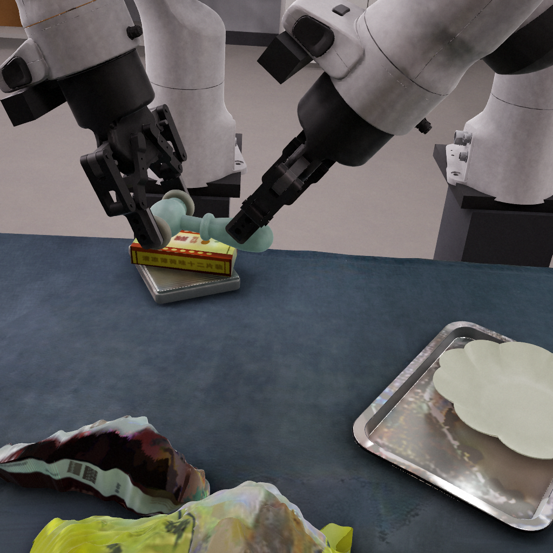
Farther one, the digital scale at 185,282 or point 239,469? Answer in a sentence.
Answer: Between the digital scale at 185,282 and point 239,469, the greater distance from the camera belongs to the digital scale at 185,282.
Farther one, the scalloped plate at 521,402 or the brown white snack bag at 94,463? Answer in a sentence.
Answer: Between the scalloped plate at 521,402 and the brown white snack bag at 94,463, the greater distance from the camera belongs to the scalloped plate.
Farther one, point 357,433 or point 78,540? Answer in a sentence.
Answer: Between point 357,433 and point 78,540, the greater distance from the camera belongs to point 357,433.
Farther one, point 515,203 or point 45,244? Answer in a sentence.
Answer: Between point 515,203 and point 45,244, the greater distance from the camera belongs to point 515,203.
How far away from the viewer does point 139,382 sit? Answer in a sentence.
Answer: Seen from the camera, point 139,382 lies at a depth of 71.8 cm.
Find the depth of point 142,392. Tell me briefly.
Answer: In camera coordinates, point 142,392 has a depth of 70.5 cm.
